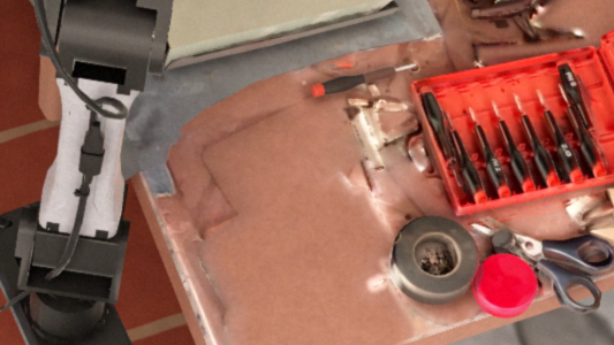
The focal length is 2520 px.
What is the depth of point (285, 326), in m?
2.184
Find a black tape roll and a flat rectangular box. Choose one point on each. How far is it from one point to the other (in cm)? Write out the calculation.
Black tape roll: at (445, 286), depth: about 220.4 cm
Flat rectangular box: at (286, 38), depth: about 231.0 cm
Difference across the image: about 26.1 cm
Depth difference = 231.0 - 220.4 = 10.6 cm
Total distance = sqrt(difference across the image^2 + depth difference^2) = sqrt(26.1^2 + 10.6^2) = 28.2 cm
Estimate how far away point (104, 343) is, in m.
2.123
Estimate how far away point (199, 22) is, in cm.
226.9
